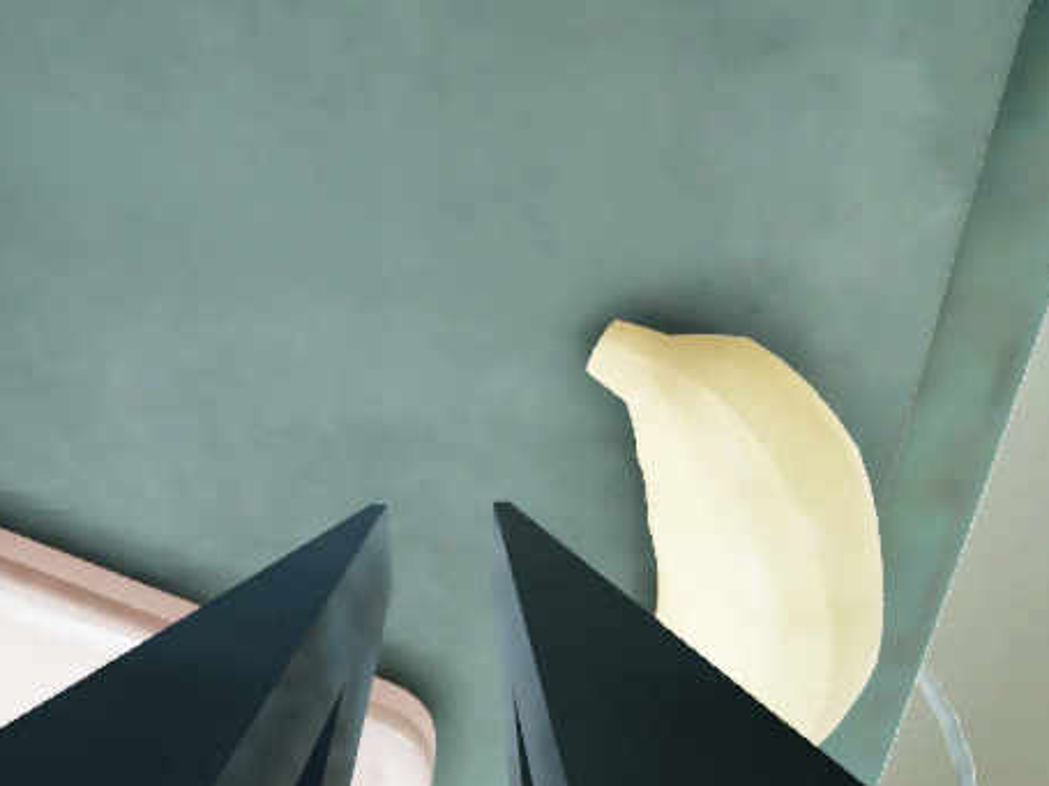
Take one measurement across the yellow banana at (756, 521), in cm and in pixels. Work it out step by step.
Actual size ≈ 3.5 cm
Opposite edges: (655, 550), (871, 490)
Size in the image = √((871 − 655)² + (550 − 490)²) = 224 px
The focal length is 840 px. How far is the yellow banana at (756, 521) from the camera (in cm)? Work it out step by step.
Distance = focal length × actual size ÷ size in the image = 840 × 3.5 ÷ 224 = 13.1 cm
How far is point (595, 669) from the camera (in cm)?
5.3
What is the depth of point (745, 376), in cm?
12.7
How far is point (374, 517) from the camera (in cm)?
7.6
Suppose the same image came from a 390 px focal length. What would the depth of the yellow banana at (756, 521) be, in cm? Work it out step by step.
Distance = focal length × actual size ÷ size in the image = 390 × 3.5 ÷ 224 = 6.1 cm
